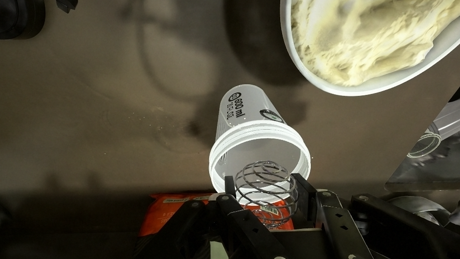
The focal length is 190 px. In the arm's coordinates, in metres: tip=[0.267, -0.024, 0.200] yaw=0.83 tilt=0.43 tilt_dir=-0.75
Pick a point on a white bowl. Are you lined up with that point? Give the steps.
White bowl: pixel (447, 46)
Going straight down, the gripper lands at: (244, 110)
Error right in the picture ≈ 0.168 m
Error up in the picture ≈ 0.086 m
Picture right, in the arm's axes = (cos(yaw), sin(yaw)) = (cos(0.83), sin(0.83)) = (0.675, 0.738)
Picture up, in the arm's axes = (-sin(yaw), cos(yaw)) = (-0.738, 0.675)
Move = error right * picture right + error up * picture up = 0.168 * (0.675, 0.738) + 0.086 * (-0.738, 0.675) = (0.050, 0.182) m
Target = tip + move = (0.267, -0.024) + (0.050, 0.182) = (0.317, 0.158) m
Distance to move = sqrt(0.050^2 + 0.182^2) = 0.189 m
Lined up (within 0.02 m)? 0.189 >= 0.02, so no
